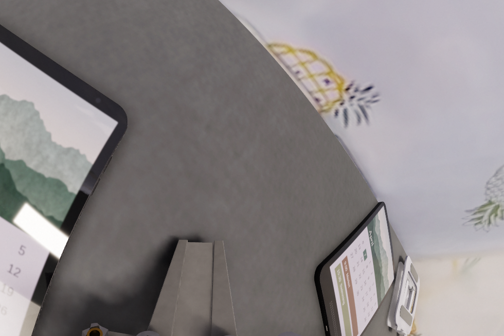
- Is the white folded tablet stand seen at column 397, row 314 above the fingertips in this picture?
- No.
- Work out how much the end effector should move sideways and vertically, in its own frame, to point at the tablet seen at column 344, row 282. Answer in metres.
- Right by 0.132 m and down by 0.094 m.
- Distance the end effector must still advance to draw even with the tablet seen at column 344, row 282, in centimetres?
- Approx. 5.6 cm.
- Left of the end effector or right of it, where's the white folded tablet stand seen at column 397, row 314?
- Right.
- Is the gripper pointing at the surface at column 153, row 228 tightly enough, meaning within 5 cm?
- Yes.
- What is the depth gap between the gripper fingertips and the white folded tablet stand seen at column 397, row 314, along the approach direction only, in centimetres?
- Approx. 7.3 cm.
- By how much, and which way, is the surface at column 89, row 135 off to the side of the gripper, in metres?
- Left by 0.055 m.
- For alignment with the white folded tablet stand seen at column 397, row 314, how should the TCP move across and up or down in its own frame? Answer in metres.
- Right by 0.276 m and down by 0.219 m.
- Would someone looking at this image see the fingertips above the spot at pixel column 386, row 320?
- Yes.
